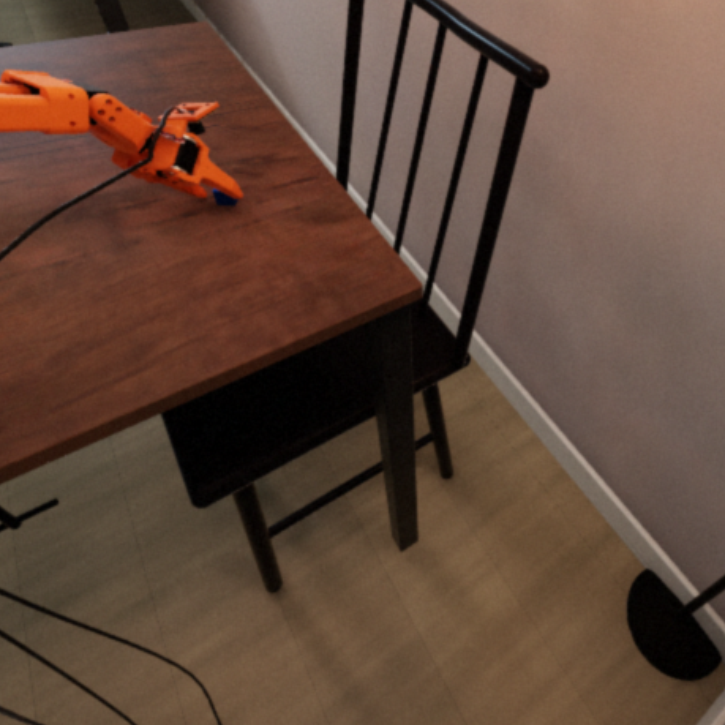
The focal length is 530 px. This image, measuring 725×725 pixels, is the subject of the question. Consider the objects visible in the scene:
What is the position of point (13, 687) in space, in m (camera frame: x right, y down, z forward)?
(-0.501, 0.481, 1.140)

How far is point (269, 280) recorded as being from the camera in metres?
0.557

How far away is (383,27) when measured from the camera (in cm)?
105.3

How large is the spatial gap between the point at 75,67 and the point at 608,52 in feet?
2.523

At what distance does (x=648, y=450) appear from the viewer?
863 mm

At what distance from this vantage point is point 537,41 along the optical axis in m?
0.655

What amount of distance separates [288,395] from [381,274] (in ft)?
1.098

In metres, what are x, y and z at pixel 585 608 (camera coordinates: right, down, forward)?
(0.449, 0.450, 1.024)

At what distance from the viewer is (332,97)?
150.9 centimetres

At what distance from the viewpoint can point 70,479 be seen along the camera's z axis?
1.341 m

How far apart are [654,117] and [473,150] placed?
0.450 metres

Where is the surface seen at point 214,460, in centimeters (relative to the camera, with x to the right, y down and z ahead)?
(-16.2, 10.5, 79.4)

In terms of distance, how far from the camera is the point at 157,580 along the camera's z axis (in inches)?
47.07

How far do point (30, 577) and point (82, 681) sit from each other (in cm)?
22.5

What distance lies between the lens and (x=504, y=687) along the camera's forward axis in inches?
38.94

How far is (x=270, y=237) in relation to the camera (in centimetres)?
59.4
